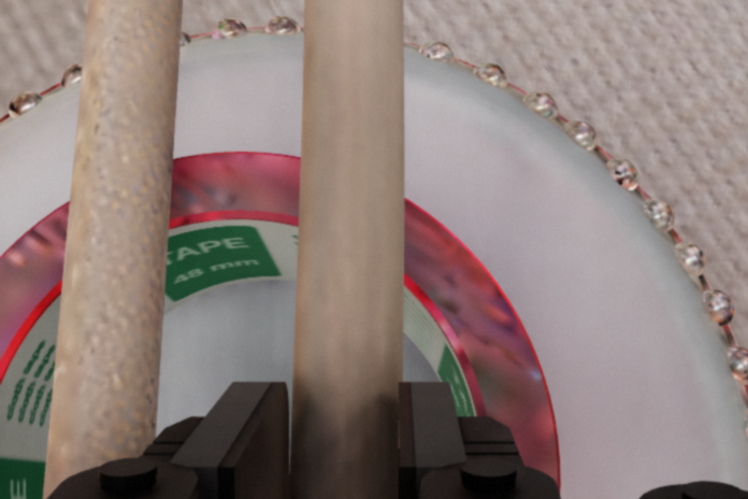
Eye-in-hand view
### Report fingertip-to-wooden drumstick seen at (116,251) range. Reply in plain English.
The gap is 5.1 centimetres.

